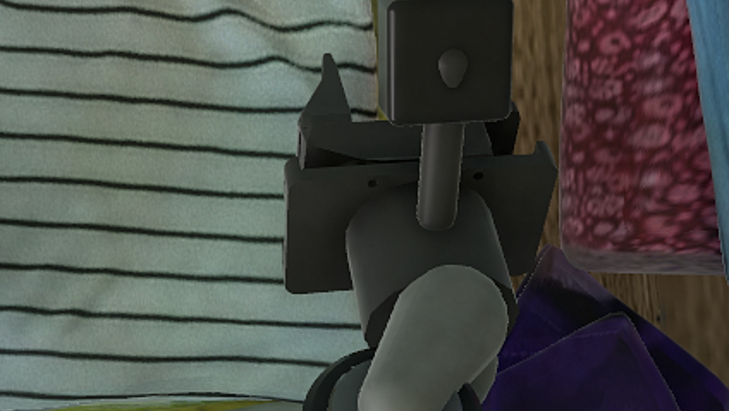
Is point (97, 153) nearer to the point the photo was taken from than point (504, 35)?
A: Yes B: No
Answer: B
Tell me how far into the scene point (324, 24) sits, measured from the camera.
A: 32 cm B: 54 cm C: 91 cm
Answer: B
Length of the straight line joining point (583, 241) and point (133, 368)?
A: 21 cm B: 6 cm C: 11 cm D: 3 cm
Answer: A
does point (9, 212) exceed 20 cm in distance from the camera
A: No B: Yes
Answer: B
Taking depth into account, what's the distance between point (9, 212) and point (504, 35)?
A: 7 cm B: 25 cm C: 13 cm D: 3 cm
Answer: B
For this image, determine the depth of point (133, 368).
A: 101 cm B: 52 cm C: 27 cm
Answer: B
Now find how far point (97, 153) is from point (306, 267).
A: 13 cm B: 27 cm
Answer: A
